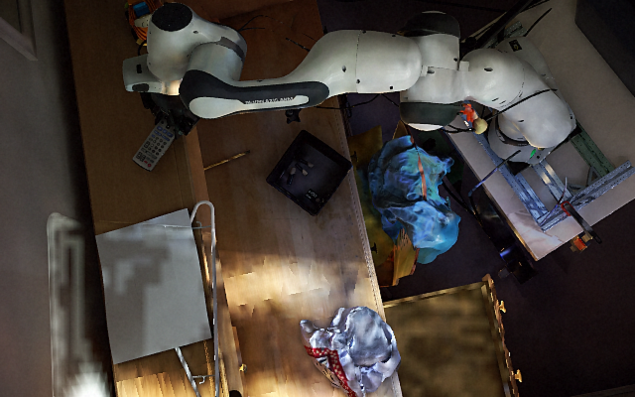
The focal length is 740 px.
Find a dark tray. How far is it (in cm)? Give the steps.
Pixel: (327, 181)
Opposite edges: (290, 199), (329, 145)
Apparent span = sqrt((329 - 290)**2 + (199 - 145)**2) = 67 px
Real span ~ 17.5 cm
Distance from the camera = focal length * real span / apparent span = 740 * 17.5 / 67 = 193.3 cm
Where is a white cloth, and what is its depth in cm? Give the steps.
Pixel: (346, 364)
Opposite edges: (338, 308), (365, 393)
Apparent span = sqrt((365 - 338)**2 + (393 - 308)**2) = 89 px
Real span ~ 22.0 cm
Distance from the camera = focal length * real span / apparent span = 740 * 22.0 / 89 = 182.9 cm
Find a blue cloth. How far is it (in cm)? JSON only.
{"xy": [386, 188], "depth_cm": 198.3}
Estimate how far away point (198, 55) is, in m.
1.300
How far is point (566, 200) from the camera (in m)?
1.876
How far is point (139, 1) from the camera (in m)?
1.636
